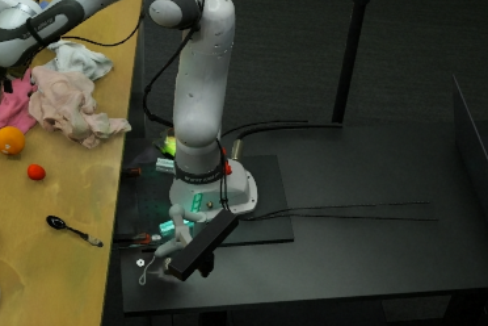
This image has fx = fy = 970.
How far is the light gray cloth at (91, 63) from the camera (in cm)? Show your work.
True size ≈ 15.7 cm
Edges: (56, 54), (111, 69)
Size in pixels = √((111 - 56)² + (69 - 54)²) = 57 px
Depth = focal length × true size / size in pixels = 970 × 15.7 / 57 = 267.2 cm
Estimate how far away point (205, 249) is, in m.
1.859
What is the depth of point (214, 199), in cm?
240.0
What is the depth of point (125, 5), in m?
2.893
